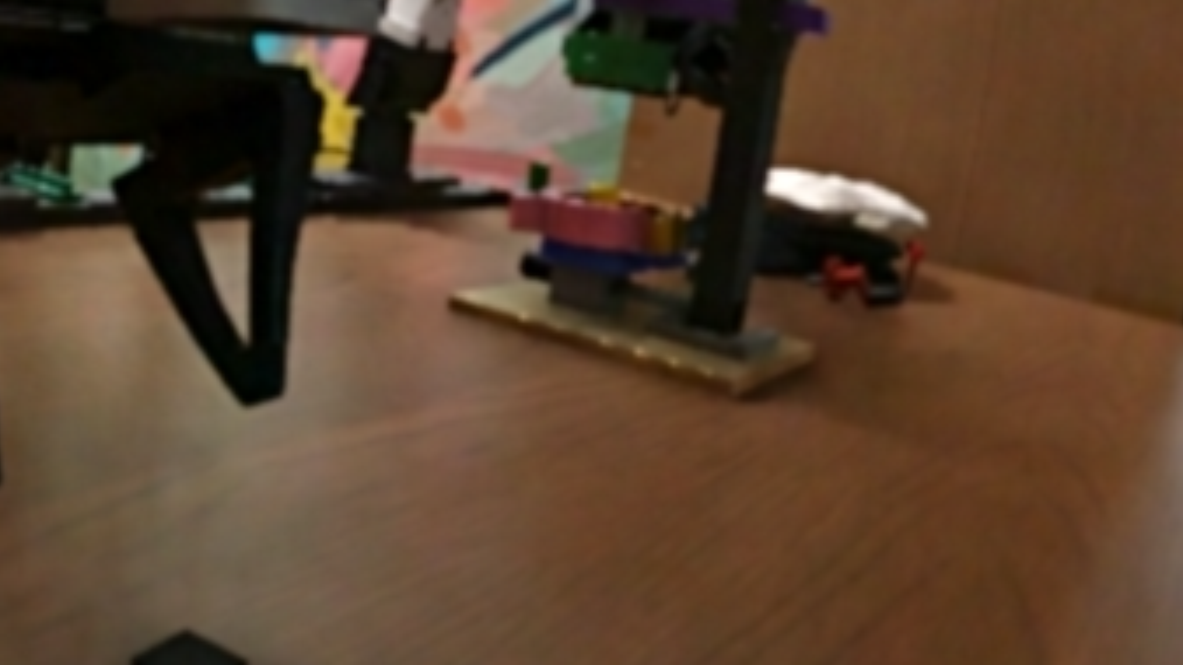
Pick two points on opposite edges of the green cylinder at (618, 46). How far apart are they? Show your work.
Actual span ≈ 6.5 cm
Opposite edges: (567, 39), (671, 54)
Apparent span = √((671 − 567)² + (54 − 39)²) = 105 px
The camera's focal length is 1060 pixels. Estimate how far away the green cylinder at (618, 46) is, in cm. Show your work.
Depth = focal length × actual span ÷ apparent span = 1060 × 6.5 ÷ 105 = 65.6 cm
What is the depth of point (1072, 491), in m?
0.46
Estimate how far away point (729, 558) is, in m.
0.36
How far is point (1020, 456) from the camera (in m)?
0.51
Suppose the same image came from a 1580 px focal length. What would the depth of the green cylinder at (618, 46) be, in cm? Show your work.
Depth = focal length × actual span ÷ apparent span = 1580 × 6.5 ÷ 105 = 97.8 cm
